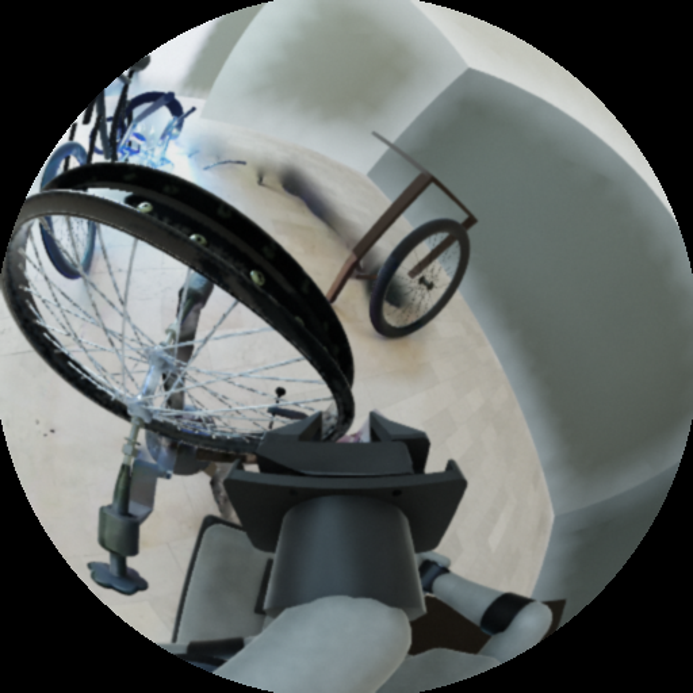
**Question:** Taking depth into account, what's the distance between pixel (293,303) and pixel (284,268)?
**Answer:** 20 mm

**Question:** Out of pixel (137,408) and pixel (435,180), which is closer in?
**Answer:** pixel (137,408)

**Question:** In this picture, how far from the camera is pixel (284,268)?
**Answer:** 119 mm

